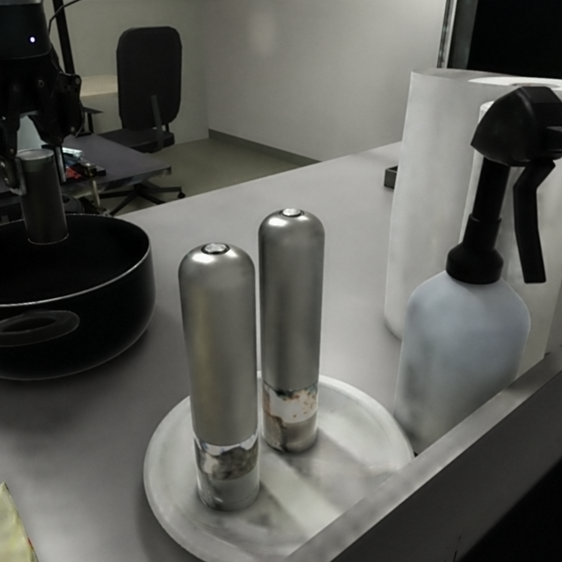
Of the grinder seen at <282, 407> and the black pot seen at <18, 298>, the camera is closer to the grinder.
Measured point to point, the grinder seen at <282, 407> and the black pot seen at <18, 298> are 44.6 cm apart.
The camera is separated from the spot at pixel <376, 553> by 32.3 cm.
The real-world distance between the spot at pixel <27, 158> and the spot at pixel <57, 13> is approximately 93.1 cm.
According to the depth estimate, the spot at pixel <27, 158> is 51.9 cm from the camera.
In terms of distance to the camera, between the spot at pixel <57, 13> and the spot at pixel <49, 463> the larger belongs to the spot at pixel <57, 13>.
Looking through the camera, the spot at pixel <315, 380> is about 46.1 cm away.
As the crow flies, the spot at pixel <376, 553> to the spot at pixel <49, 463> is 30.3 cm.
